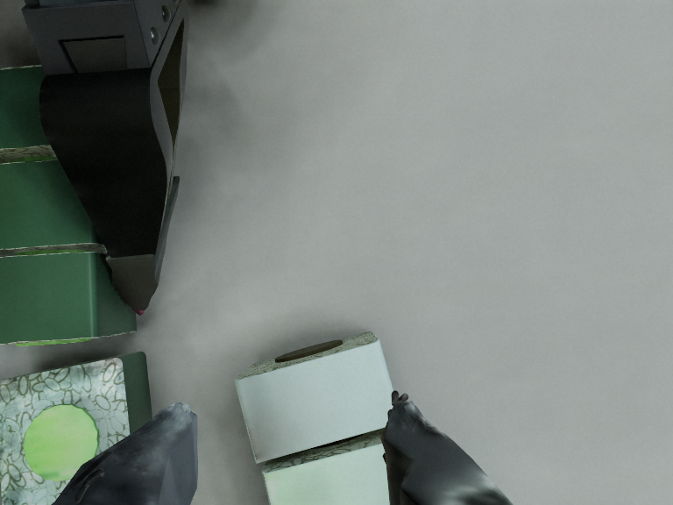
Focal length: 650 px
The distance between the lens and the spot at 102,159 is 12.5 centimetres.
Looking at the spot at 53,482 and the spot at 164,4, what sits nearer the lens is the spot at 164,4.
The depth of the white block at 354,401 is 15.5 centimetres.
